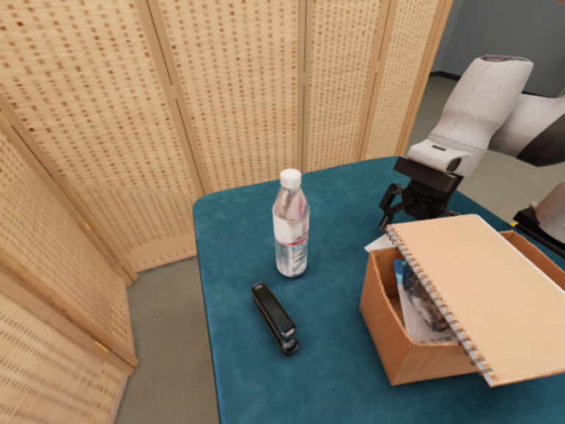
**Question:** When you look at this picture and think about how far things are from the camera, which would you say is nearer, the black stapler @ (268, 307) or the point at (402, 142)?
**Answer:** black stapler @ (268, 307)

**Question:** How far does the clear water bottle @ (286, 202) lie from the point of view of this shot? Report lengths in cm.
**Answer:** 37.8

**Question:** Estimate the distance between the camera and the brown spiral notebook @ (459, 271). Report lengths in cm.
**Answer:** 32.0

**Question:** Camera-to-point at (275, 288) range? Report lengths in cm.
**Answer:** 48.0

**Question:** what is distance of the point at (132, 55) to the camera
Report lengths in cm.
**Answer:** 81.3

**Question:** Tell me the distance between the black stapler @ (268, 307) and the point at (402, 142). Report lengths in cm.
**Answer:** 169.0

